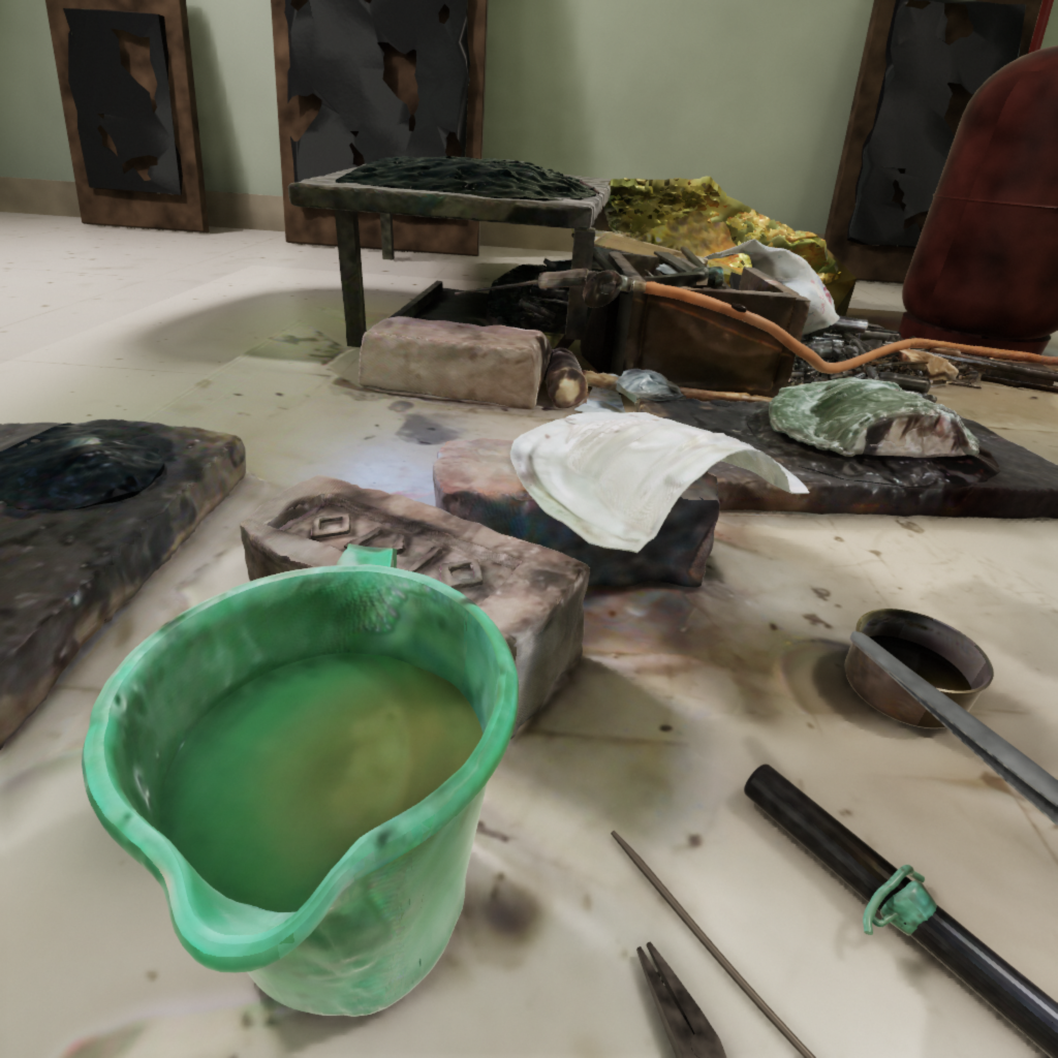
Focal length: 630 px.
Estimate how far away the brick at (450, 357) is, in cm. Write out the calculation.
Physical size ≈ 25.8 cm
Opposite edges: (361, 345), (545, 371)
Apparent size = √((545 - 361)² + (371 - 345)²) = 186 px
Distance from the camera = focal length × physical size / apparent size = 630 × 25.8 / 186 = 87.4 cm
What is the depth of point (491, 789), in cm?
36.6
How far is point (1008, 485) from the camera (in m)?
0.673
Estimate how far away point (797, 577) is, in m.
0.570
